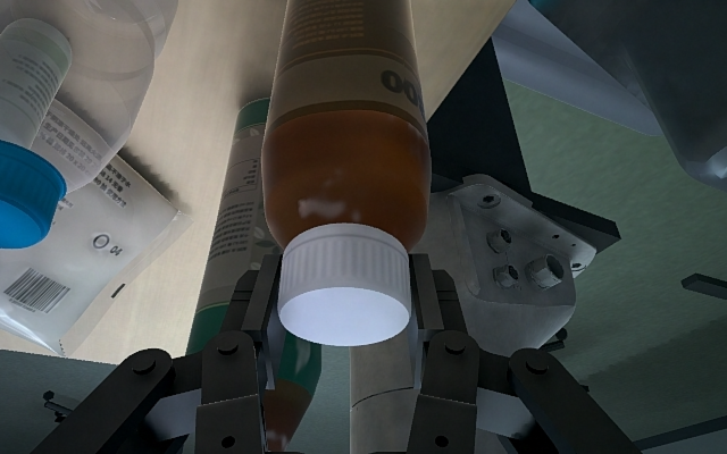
Between the spot at pixel (x=312, y=279) and the spot at pixel (x=283, y=57), the one more in the foreground is the spot at pixel (x=312, y=279).
As far as I can tell, the spot at pixel (x=400, y=395) is 302 millimeters from the camera.
Out of the spot at pixel (x=133, y=314) and the spot at pixel (x=556, y=83), closest to the camera is the spot at pixel (x=133, y=314).
Weighing the spot at pixel (x=471, y=22) against the spot at pixel (x=303, y=188) for camera distance, the nearer is the spot at pixel (x=303, y=188).
